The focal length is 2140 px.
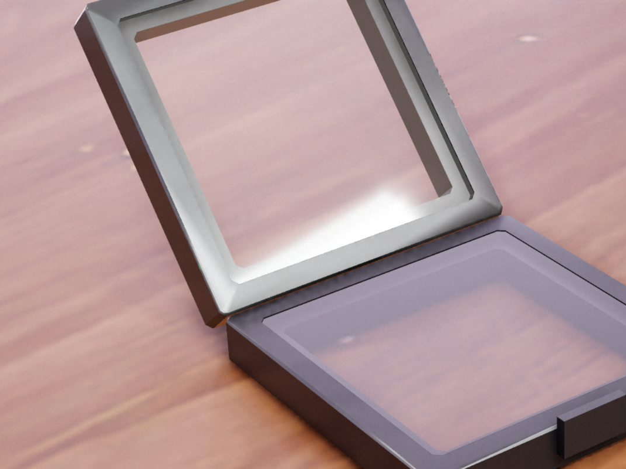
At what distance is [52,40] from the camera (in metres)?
0.56

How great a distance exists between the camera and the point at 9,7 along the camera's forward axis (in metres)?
0.58

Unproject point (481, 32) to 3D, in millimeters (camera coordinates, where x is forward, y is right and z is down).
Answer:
(548, 43, -52)

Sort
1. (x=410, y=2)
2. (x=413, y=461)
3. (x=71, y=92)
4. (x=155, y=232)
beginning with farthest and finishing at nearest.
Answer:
(x=410, y=2), (x=71, y=92), (x=155, y=232), (x=413, y=461)

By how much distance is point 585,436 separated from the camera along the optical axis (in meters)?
0.37

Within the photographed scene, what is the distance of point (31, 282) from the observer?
44.6 cm

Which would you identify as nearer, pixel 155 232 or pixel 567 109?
pixel 155 232

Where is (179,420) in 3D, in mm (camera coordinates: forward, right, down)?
(397, -25, 34)

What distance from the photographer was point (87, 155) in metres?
0.50

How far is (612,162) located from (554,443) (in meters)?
0.12

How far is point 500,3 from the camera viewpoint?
564 millimetres

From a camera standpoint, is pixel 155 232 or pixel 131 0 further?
pixel 155 232

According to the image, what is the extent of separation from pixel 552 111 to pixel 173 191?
0.406 ft

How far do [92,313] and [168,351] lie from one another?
2.3 centimetres

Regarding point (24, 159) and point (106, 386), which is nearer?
point (106, 386)

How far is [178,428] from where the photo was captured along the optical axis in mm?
394

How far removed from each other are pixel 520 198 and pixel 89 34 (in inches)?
4.11

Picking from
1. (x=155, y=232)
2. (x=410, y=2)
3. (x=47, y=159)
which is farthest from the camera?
(x=410, y=2)

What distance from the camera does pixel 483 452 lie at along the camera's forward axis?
0.36 metres

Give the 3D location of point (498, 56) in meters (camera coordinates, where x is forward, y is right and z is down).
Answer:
(0.534, 0.046, -0.044)

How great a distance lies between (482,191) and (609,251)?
1.16 inches

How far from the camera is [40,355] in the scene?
16.54 inches

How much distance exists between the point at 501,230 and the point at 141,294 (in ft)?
0.25
